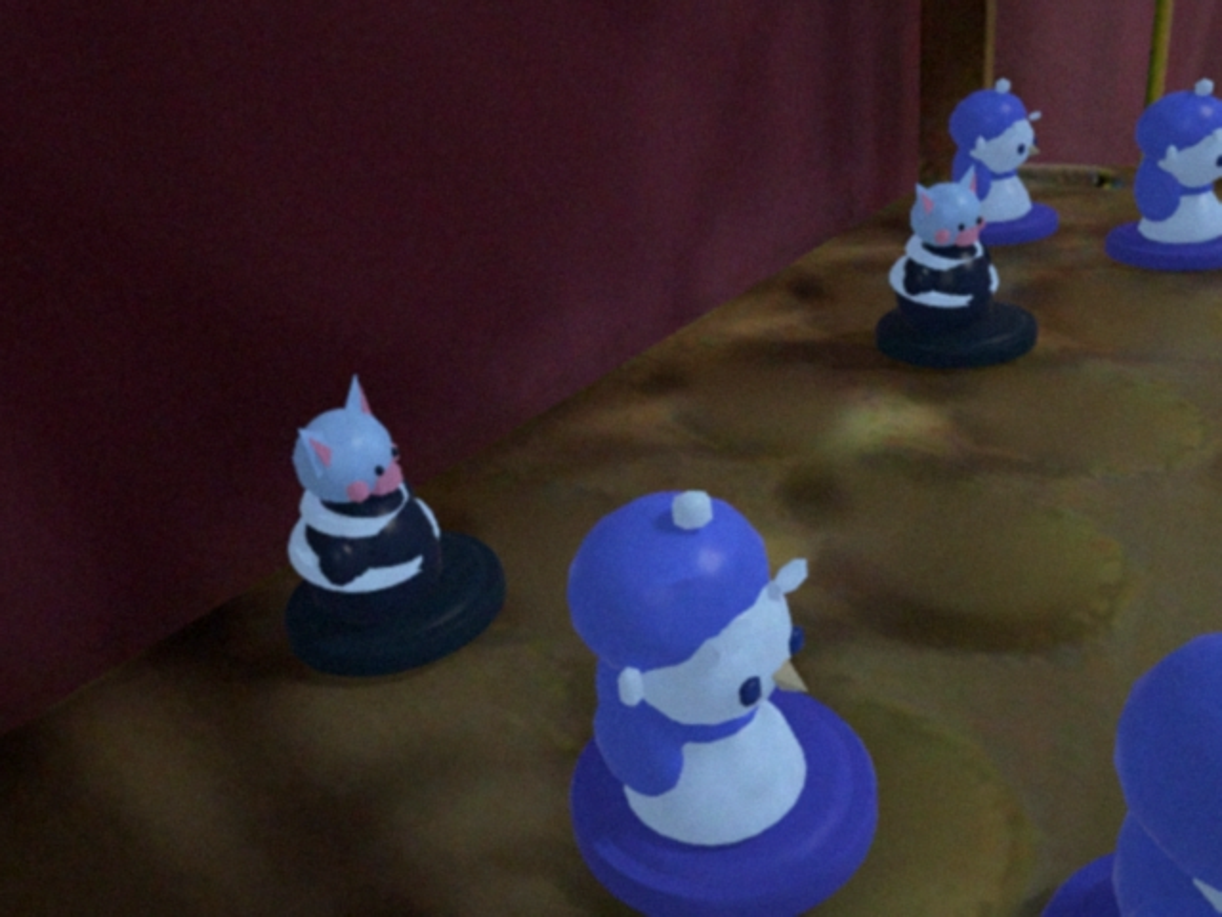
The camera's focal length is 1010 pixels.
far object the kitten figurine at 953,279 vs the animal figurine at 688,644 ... The kitten figurine
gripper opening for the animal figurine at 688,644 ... 2.6 cm
